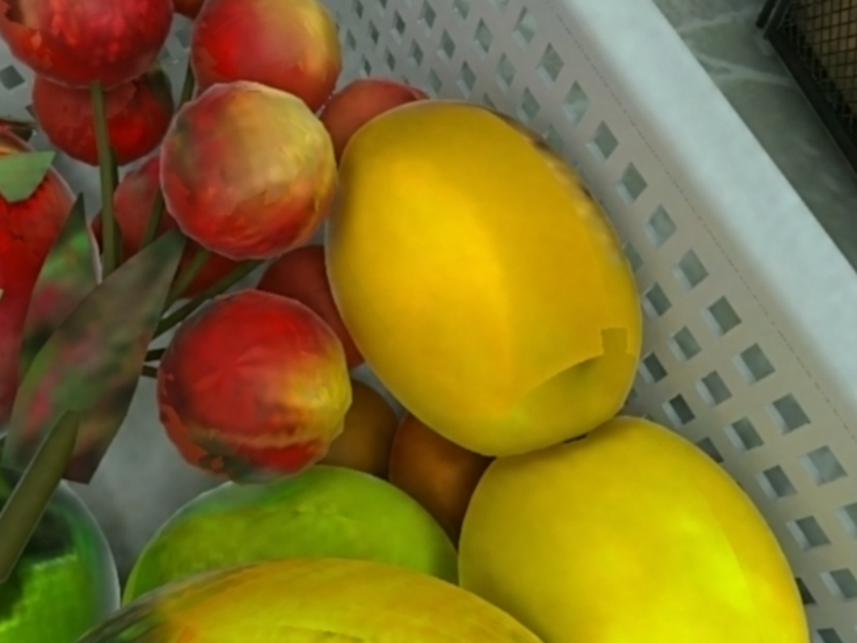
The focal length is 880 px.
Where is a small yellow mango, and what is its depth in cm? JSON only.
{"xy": [525, 328], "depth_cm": 16.4}
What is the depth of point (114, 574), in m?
0.223
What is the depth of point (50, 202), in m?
0.218
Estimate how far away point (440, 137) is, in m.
0.182
